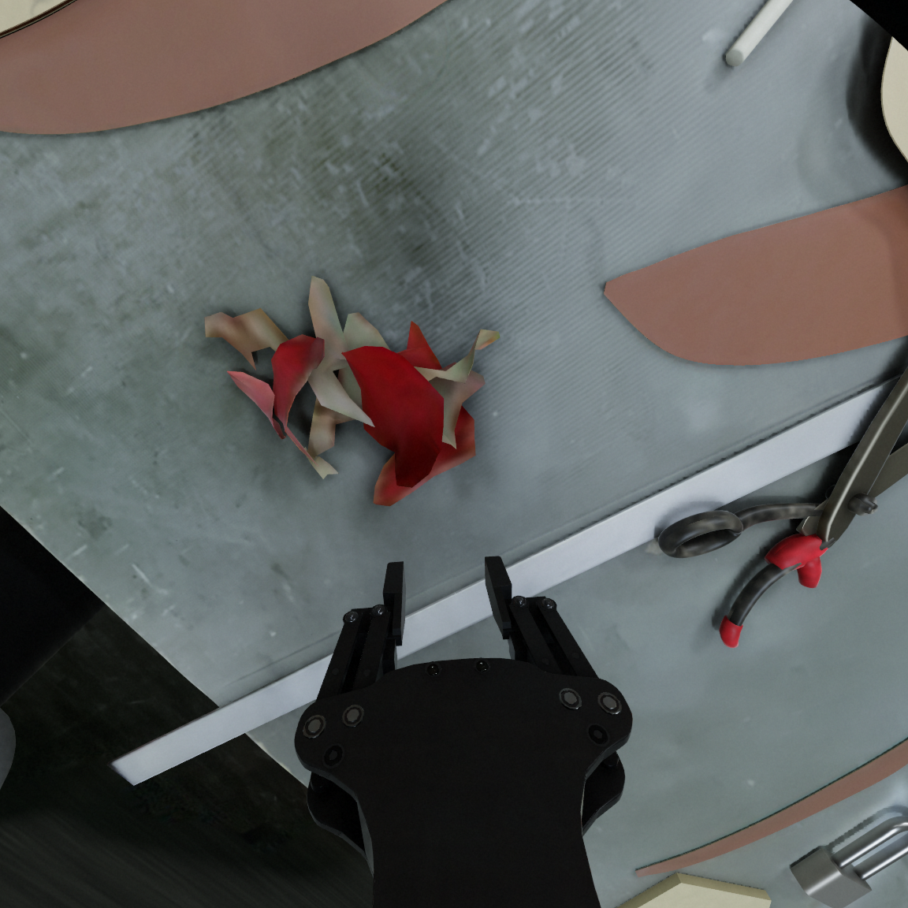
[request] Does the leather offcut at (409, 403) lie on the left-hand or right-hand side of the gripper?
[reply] left
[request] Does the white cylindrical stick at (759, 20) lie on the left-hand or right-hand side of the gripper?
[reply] right
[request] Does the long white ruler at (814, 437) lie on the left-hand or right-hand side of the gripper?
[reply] right
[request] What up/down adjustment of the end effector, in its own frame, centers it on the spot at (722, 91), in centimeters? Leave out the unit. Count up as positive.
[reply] 20.8
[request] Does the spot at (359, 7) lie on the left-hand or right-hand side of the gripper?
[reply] left
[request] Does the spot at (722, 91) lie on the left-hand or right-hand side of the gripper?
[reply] right
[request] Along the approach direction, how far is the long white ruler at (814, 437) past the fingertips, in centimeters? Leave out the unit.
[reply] 4.5
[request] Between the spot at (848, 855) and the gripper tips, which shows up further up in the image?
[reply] the gripper tips
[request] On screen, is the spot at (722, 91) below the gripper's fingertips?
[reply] no
